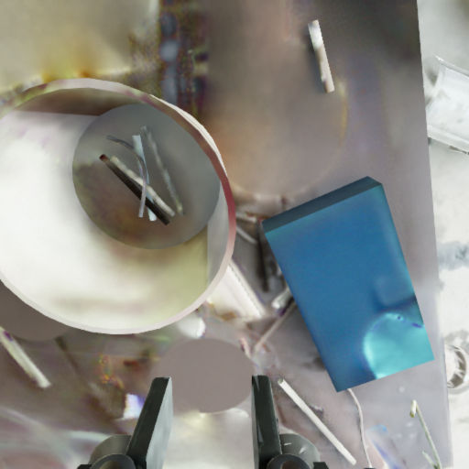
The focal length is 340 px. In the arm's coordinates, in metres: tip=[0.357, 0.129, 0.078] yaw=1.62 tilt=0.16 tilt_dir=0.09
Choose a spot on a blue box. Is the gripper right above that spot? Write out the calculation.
Blue box: pixel (345, 265)
Spot straight below the gripper: (220, 269)
Error right in the picture ~ 0.078 m
Error up in the picture ~ 0.014 m
Picture right, in the arm's axes = (cos(yaw), sin(yaw)) = (cos(1.62), sin(1.62)) = (-0.049, 0.999)
Picture up, in the arm's axes = (-sin(yaw), cos(yaw)) = (-0.999, -0.049)
Move = error right * picture right + error up * picture up = 0.078 * (-0.049, 0.999) + 0.014 * (-0.999, -0.049) = (-0.018, 0.077) m
Goal = tip + move = (0.357, 0.129) + (-0.018, 0.077) = (0.339, 0.206) m
Length of the move = sqrt((-0.018)**2 + 0.077**2) = 0.079 m
Lined up (within 0.02 m)? 0.079 >= 0.02, so no
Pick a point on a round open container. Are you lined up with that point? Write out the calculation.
Round open container: pixel (53, 250)
Spot straight below the gripper: (220, 269)
Error right in the picture ~ -0.085 m
Error up in the picture ~ 0.036 m
Picture right, in the arm's axes = (cos(yaw), sin(yaw)) = (cos(1.62), sin(1.62)) = (-0.049, 0.999)
Picture up, in the arm's axes = (-sin(yaw), cos(yaw)) = (-0.999, -0.049)
Move = error right * picture right + error up * picture up = -0.085 * (-0.049, 0.999) + 0.036 * (-0.999, -0.049) = (-0.032, -0.087) m
Goal = tip + move = (0.357, 0.129) + (-0.032, -0.087) = (0.325, 0.042) m
Length of the move = sqrt((-0.032)**2 + (-0.087)**2) = 0.093 m
Lined up (within 0.02 m)? 0.093 >= 0.02, so no
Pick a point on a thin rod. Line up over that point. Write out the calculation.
Thin rod: pixel (309, 414)
Spot straight below the gripper: (220, 269)
Error right in the picture ~ 0.071 m
Error up in the picture ~ -0.131 m
Picture right, in the arm's axes = (cos(yaw), sin(yaw)) = (cos(1.62), sin(1.62)) = (-0.049, 0.999)
Picture up, in the arm's axes = (-sin(yaw), cos(yaw)) = (-0.999, -0.049)
Move = error right * picture right + error up * picture up = 0.071 * (-0.049, 0.999) + (-0.131) * (-0.999, -0.049) = (0.127, 0.077) m
Goal = tip + move = (0.357, 0.129) + (0.127, 0.077) = (0.484, 0.206) m
Length of the move = sqrt(0.127**2 + 0.077**2) = 0.149 m
Already lined up (within 0.02 m)? 0.149 >= 0.02, so no
